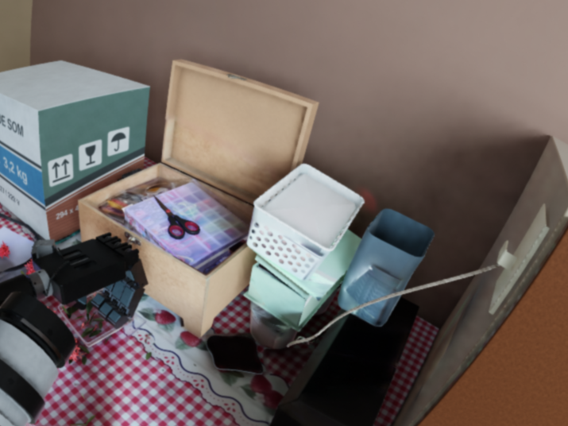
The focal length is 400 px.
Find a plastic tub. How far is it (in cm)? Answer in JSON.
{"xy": [267, 327], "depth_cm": 71.6}
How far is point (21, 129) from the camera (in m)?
0.677
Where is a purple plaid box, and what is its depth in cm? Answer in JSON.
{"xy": [197, 249], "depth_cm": 74.0}
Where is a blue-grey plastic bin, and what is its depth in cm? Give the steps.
Position in the image: (367, 270)
Endpoints: (355, 253), (409, 279)
Size in pixels = sqrt((409 - 355)^2 + (279 - 253)^2) = 60 px
True size ≈ 9.8 cm
Depth = focal length * true size / size in pixels = 400 * 9.8 / 60 = 65.3 cm
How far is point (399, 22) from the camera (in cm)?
68.7
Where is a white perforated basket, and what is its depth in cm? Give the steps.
Position in the image: (256, 222)
Endpoints: (262, 194), (338, 242)
Size in pixels = sqrt((338 - 262)^2 + (242 - 194)^2) = 90 px
True size ≈ 14.3 cm
Depth = focal length * true size / size in pixels = 400 * 14.3 / 90 = 63.6 cm
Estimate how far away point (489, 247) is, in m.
0.788
